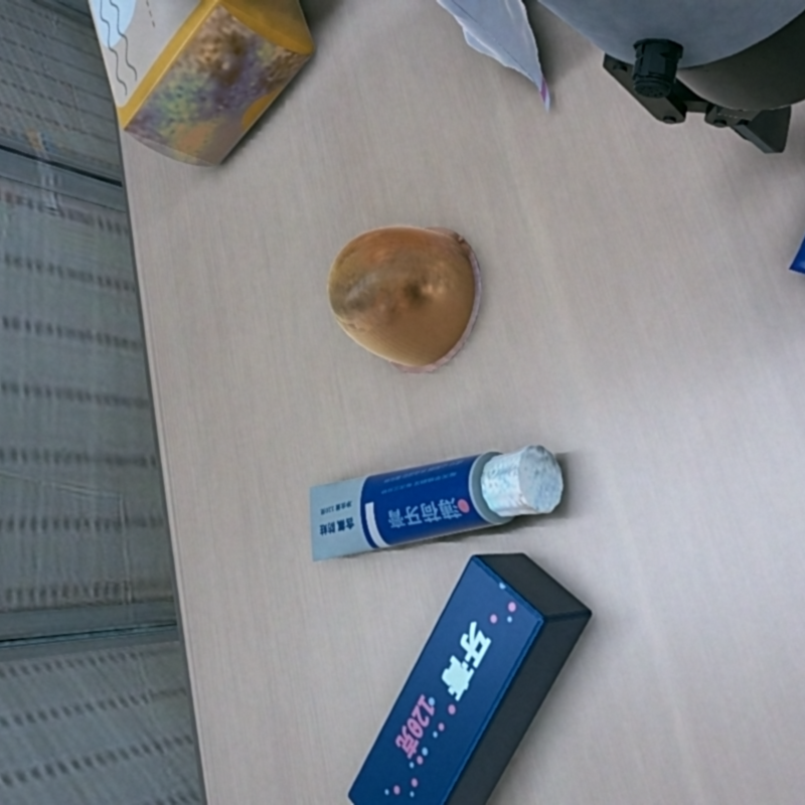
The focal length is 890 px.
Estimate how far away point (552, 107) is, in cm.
46.3
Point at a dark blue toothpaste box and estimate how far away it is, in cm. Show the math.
Position in the image: (429, 727)
Endpoints: (414, 666), (530, 726)
Size in pixels = sqrt((530 - 414)**2 + (726 - 666)**2) = 131 px
Actual size ~ 6.2 cm
Depth = focal length * actual size / size in pixels = 890 * 6.2 / 131 = 42.1 cm
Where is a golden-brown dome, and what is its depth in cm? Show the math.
Position in the image: (418, 273)
Endpoints: (329, 299), (480, 299)
Size in pixels = 480 - 329 = 151 px
Actual size ~ 7.9 cm
Depth = focal length * actual size / size in pixels = 890 * 7.9 / 151 = 46.6 cm
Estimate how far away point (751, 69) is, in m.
0.22
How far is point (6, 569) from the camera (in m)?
0.80
